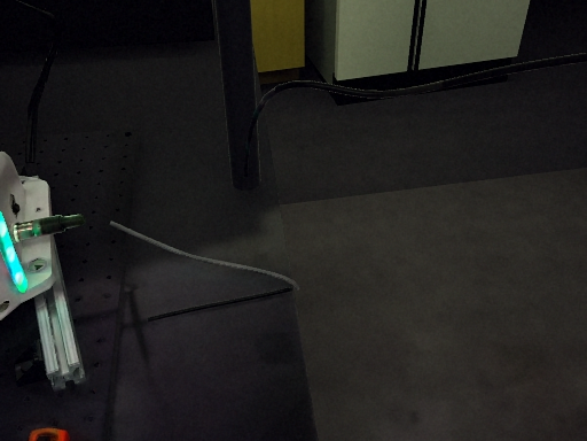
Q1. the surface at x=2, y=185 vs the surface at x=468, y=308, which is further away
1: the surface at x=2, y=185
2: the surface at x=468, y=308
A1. 2

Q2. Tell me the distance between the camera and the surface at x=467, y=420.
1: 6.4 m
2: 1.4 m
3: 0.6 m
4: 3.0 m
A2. 2

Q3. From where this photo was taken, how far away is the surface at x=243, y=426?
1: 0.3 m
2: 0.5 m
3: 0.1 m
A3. 2

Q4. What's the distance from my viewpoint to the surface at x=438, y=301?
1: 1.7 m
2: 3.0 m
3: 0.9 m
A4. 1

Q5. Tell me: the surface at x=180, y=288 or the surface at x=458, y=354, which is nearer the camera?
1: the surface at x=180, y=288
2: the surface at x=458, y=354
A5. 1

